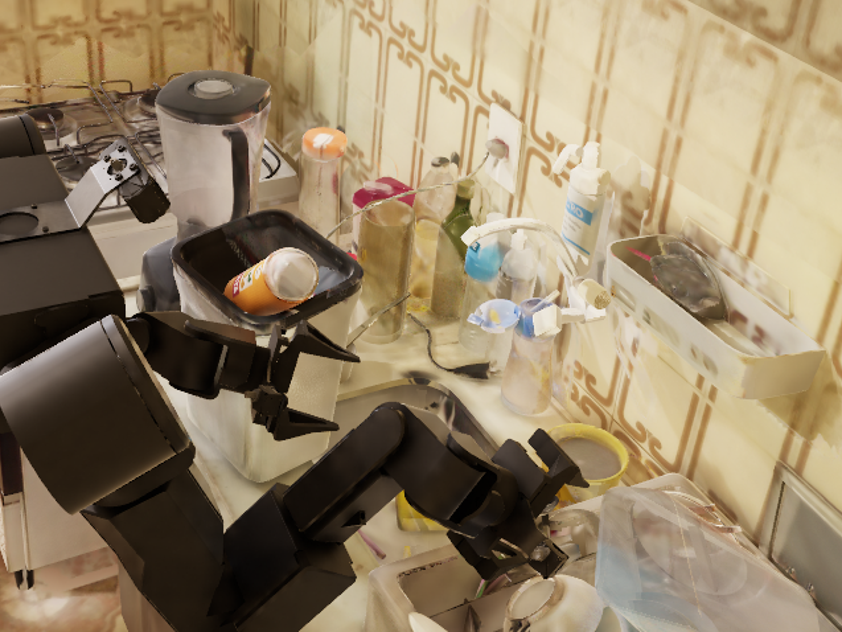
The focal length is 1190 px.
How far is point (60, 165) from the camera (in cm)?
212.6
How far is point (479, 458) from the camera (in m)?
1.081
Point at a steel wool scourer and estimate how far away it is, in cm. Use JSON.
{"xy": [684, 276], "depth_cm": 140.1}
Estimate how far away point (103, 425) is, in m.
0.862
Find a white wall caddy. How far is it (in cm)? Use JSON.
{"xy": [730, 364], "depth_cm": 126.4}
